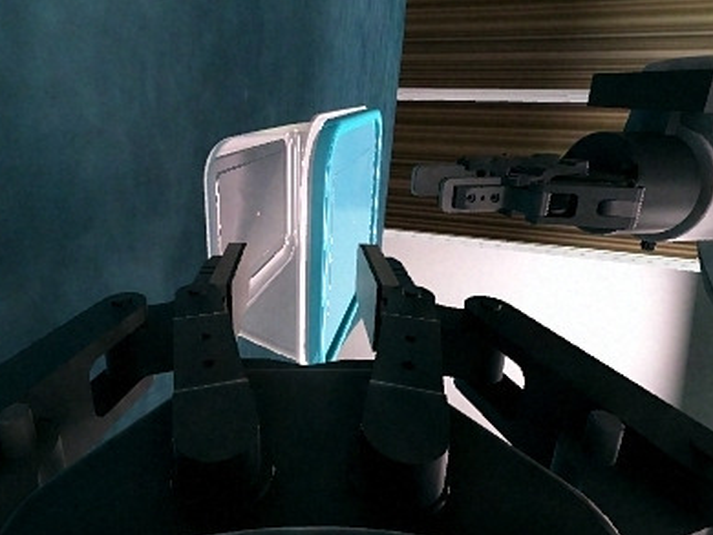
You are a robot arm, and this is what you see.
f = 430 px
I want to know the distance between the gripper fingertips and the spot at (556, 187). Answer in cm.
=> 18.0 cm
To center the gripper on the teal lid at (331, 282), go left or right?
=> right
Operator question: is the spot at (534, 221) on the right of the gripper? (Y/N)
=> Y
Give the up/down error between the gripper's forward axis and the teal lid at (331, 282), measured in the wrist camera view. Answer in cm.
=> down by 1.9 cm
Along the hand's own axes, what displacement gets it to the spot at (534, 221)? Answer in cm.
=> right by 14.0 cm, then down by 1.3 cm, then forward by 10.4 cm
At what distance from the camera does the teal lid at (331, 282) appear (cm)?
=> 19.1 cm
